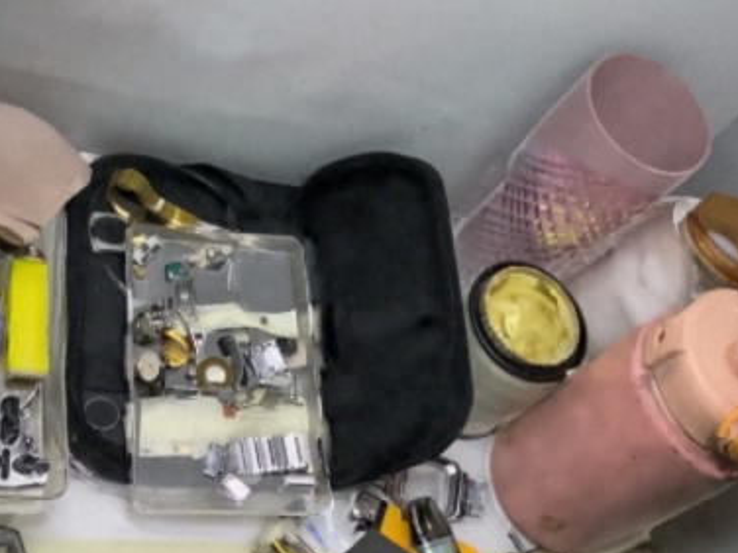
> distance camera the yellow lighter at pixel (22, 291)
Answer in a sentence.
The distance between the lens and the yellow lighter at pixel (22, 291) is 62 centimeters.
> If I'm looking through this camera, how far away is the pink water bottle at pixel (601, 473)? Answer in a sentence.
The pink water bottle at pixel (601, 473) is at a depth of 64 centimeters.
> Tell me the distance from the camera to the pink textured plastic container at pixel (558, 175). Answer in a sentence.
The pink textured plastic container at pixel (558, 175) appears at a camera distance of 64 centimeters.
> How far away from the viewer does the clear parts tray at pixel (267, 263) sit? Answer in a sentence.
From where the picture was taken, the clear parts tray at pixel (267, 263) is about 71 centimeters away.
> The clear parts tray at pixel (267, 263) is how far from the pink water bottle at pixel (601, 473)? Answer in a sentence.
A straight line from the pink water bottle at pixel (601, 473) to the clear parts tray at pixel (267, 263) would be 23 centimeters long.
